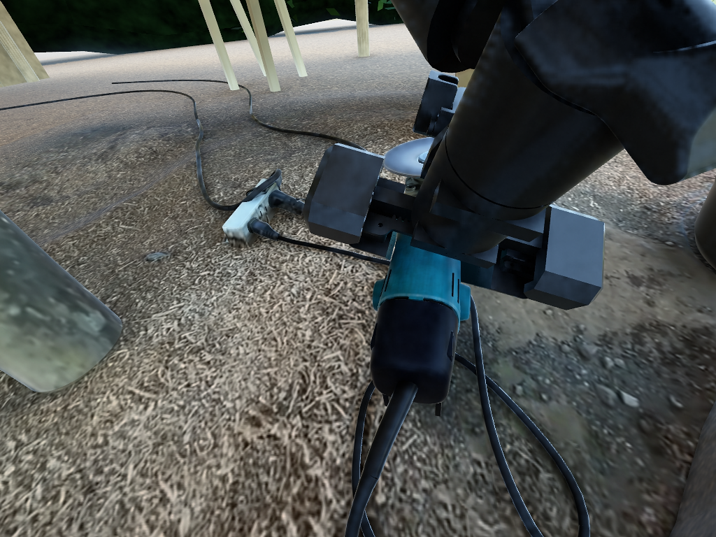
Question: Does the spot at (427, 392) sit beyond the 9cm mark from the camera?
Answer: yep

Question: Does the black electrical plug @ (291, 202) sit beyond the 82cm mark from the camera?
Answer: nope

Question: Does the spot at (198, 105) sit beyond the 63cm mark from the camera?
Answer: yep

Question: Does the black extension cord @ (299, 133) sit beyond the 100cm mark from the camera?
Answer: nope

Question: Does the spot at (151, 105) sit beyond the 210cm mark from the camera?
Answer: nope

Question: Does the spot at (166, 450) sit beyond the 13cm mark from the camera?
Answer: yep

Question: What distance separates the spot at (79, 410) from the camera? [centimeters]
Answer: 25.2

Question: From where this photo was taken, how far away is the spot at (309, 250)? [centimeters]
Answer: 36.4

